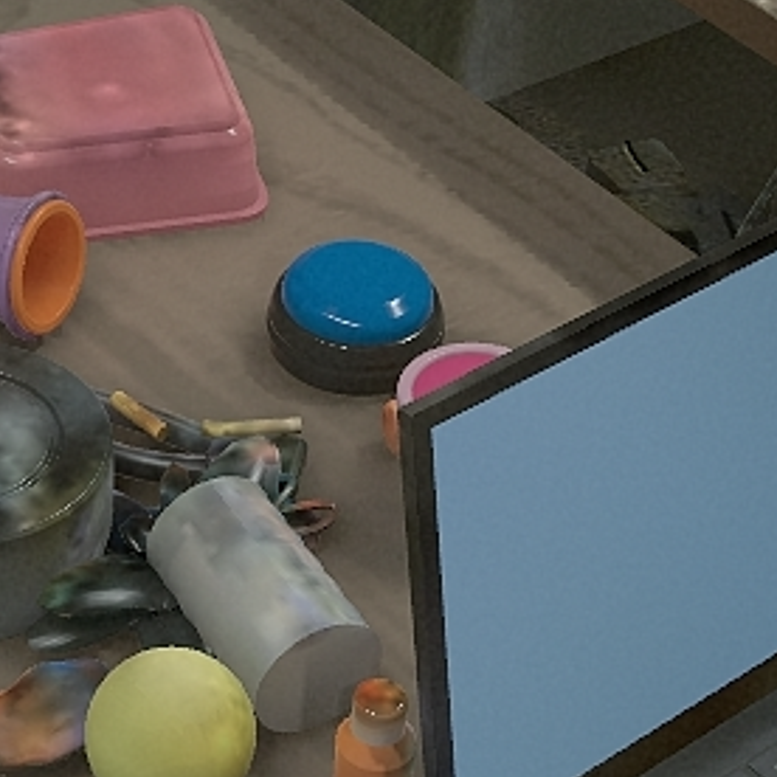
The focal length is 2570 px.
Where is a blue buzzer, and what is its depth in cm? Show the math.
Position in the image: (367, 316)
Edges: (264, 318), (444, 318)
Size in pixels = 444 − 264 = 180 px
Actual size ≈ 8.4 cm
Distance from the camera = focal length × actual size ÷ size in pixels = 2570 × 8.4 ÷ 180 = 119.9 cm
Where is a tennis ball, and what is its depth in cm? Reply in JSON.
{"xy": [159, 758], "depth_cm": 94.8}
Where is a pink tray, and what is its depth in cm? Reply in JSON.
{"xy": [105, 144], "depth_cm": 125.9}
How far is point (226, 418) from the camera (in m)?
1.178
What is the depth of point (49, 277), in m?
1.228
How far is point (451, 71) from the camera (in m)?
2.653
